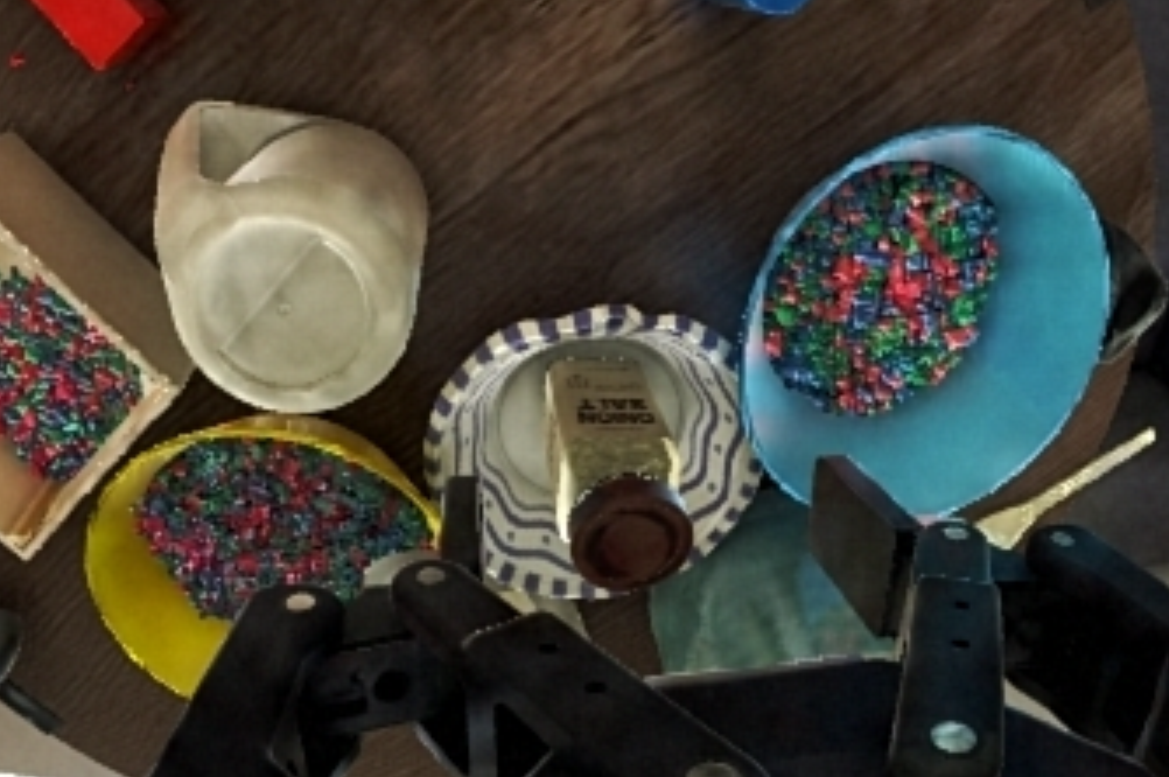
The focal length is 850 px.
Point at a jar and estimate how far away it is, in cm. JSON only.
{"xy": [614, 397], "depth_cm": 33.7}
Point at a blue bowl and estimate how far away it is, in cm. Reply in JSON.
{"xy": [890, 309], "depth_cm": 34.0}
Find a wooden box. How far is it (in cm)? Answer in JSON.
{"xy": [12, 281], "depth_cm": 33.8}
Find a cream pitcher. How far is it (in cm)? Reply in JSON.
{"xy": [274, 316], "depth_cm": 25.1}
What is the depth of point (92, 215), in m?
0.327
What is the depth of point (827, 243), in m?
0.333
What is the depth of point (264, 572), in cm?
39.2
